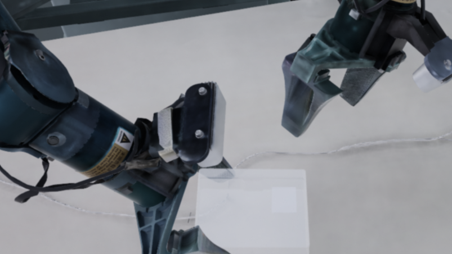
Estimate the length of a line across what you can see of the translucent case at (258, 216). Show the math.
Real size ≈ 10.8 cm
Opposite edges: (195, 216), (308, 217)
Apparent size = √((308 − 195)² + (217 − 216)²) = 113 px
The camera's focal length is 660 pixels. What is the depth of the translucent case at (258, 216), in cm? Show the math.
Depth = focal length × real size ÷ apparent size = 660 × 10.8 ÷ 113 = 63.1 cm
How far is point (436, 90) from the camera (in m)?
0.83
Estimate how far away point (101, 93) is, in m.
0.83
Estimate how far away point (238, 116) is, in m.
0.80
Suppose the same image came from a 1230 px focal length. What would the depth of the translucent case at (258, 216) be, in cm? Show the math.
Depth = focal length × real size ÷ apparent size = 1230 × 10.8 ÷ 113 = 117.6 cm
